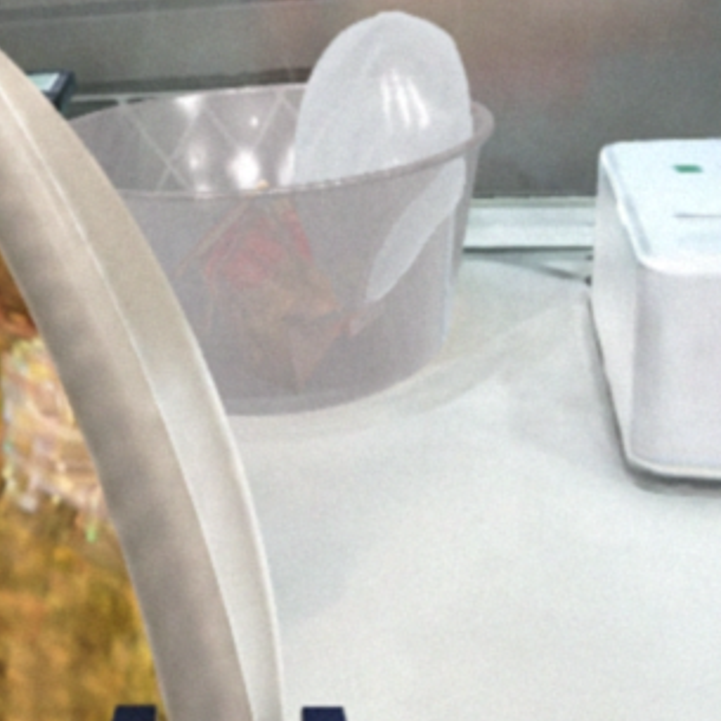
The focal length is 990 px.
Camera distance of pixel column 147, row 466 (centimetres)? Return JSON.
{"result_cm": 6.6}
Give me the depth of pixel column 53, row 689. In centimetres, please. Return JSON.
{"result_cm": 10.7}
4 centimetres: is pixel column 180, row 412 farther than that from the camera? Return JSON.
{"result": true}
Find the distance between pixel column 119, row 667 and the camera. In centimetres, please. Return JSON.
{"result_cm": 10.5}
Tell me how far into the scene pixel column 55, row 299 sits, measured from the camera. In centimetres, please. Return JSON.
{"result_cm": 6.6}
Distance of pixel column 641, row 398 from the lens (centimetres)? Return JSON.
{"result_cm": 38.8}
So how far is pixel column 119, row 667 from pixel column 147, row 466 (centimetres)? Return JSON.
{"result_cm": 4.8}
